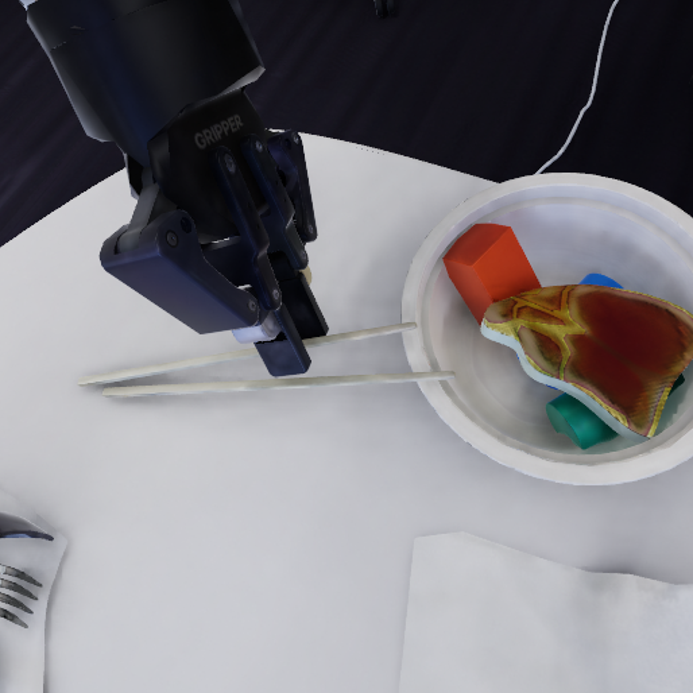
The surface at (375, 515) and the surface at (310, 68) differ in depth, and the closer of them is the surface at (375, 515).
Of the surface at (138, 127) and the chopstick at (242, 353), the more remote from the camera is the chopstick at (242, 353).
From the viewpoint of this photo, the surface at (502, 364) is 29.8 cm away.
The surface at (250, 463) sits 31.3 cm from the camera.
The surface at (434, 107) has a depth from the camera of 132.2 cm.
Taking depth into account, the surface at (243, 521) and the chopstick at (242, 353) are 8.8 cm apart.
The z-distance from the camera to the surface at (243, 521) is 30.3 cm.
